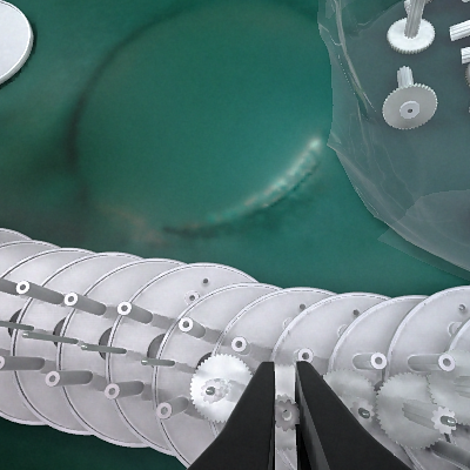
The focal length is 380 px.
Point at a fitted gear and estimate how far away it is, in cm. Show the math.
Position in the image: (407, 402)
Opposite edges: (384, 433), (430, 397)
Size in the image = √((430 − 384)² + (433 − 397)²) = 58 px
True size ≈ 1.7 cm
Depth = focal length × true size ÷ size in the image = 380 × 1.7 ÷ 58 = 11.1 cm
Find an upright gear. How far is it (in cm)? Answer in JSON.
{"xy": [418, 39], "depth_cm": 17.5}
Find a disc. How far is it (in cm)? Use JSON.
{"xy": [358, 351], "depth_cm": 12.6}
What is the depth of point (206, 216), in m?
0.164
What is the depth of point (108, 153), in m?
0.184
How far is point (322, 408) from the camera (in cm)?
6.3
